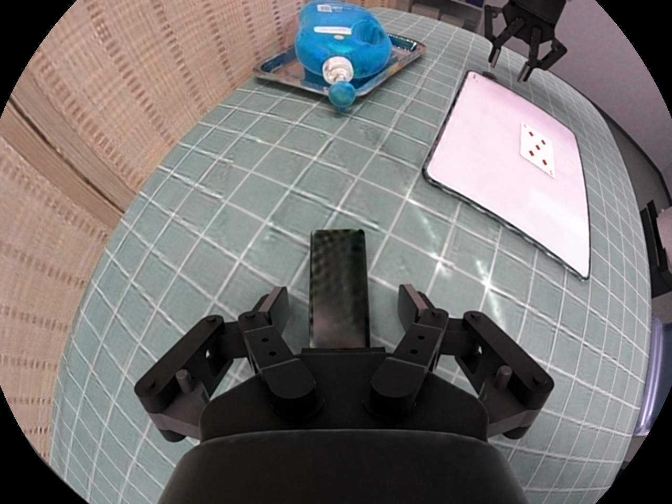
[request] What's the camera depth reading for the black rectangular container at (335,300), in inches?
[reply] Approx. 5.6 inches
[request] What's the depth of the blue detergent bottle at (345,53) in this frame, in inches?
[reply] Approx. 8.9 inches
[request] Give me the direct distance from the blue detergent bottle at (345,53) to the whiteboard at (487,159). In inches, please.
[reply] Approx. 7.9 inches
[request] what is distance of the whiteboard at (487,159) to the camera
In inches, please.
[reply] Approx. 8.7 inches
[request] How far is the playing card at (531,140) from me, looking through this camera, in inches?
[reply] Approx. 9.2 inches
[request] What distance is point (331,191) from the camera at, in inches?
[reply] Approx. 8.3 inches
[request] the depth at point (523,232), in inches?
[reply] Approx. 7.4 inches
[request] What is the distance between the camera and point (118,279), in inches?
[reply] Approx. 7.3 inches
